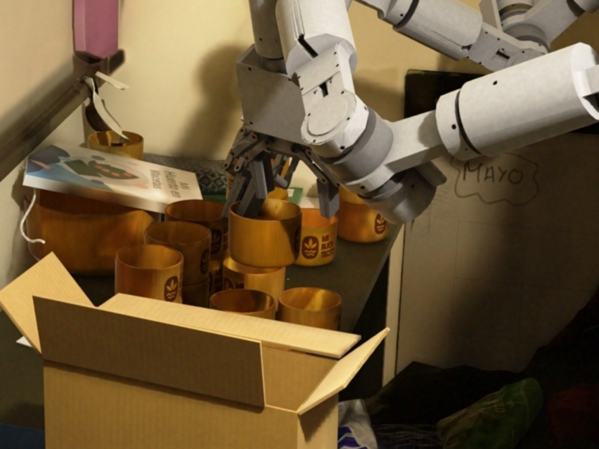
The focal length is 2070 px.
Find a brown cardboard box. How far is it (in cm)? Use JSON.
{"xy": [120, 363], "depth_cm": 201.3}
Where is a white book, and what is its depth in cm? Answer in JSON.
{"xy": [126, 180], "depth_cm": 290.9}
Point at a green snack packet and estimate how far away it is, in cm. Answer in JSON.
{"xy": [481, 431], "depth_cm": 293.0}
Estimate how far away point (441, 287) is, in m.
3.201
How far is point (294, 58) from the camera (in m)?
2.035
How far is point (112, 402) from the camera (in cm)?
204.0
